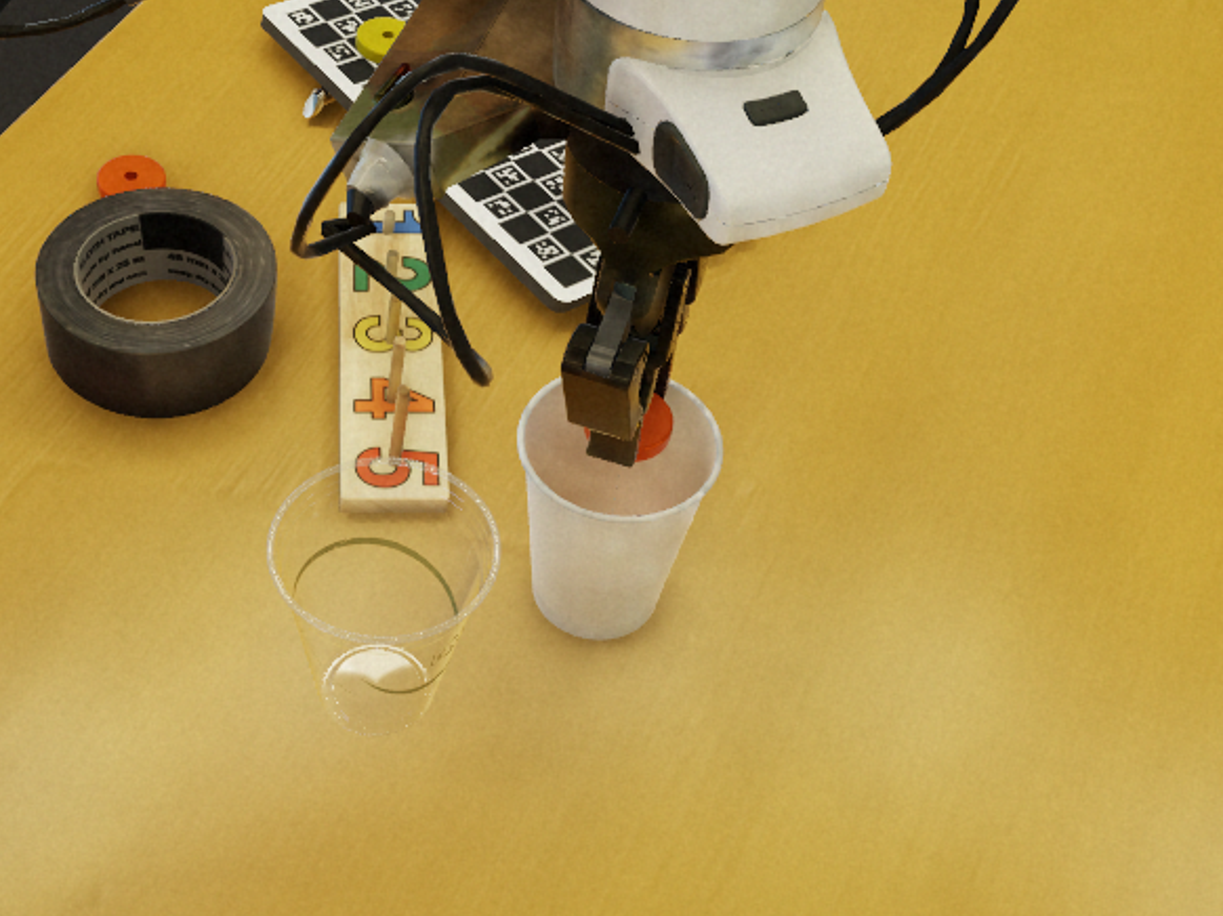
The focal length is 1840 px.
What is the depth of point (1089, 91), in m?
1.15
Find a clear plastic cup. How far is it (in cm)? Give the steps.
Pixel: (351, 595)
Endpoints: (315, 681), (429, 464)
Size in the image = √((429 − 315)² + (681 − 464)²) = 245 px
Actual size ≈ 10.5 cm
Depth = focal length × actual size ÷ size in the image = 1840 × 10.5 ÷ 245 = 78.9 cm
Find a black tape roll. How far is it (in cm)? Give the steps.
Pixel: (230, 253)
Endpoints: (38, 302), (274, 302)
Size in the image = 274 − 38 = 236 px
Actual size ≈ 11.5 cm
Depth = focal length × actual size ÷ size in the image = 1840 × 11.5 ÷ 236 = 89.7 cm
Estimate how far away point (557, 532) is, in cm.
79.5
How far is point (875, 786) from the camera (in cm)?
82.0
